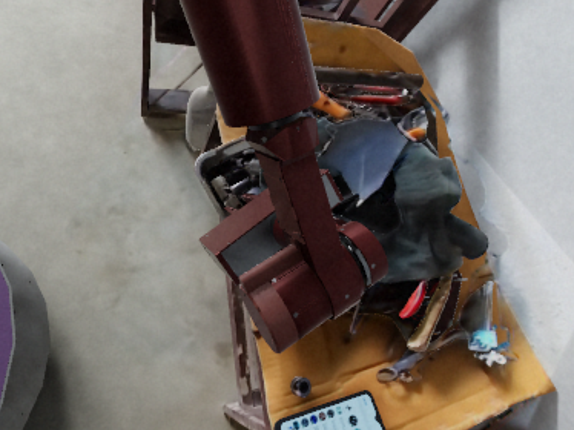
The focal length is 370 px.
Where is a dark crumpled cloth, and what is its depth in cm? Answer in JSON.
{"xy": [439, 188], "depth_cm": 63.3}
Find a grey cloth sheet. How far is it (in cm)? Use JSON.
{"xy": [369, 160], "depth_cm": 60.7}
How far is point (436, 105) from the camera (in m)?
0.88
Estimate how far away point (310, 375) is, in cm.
55.0
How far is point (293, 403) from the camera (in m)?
0.52
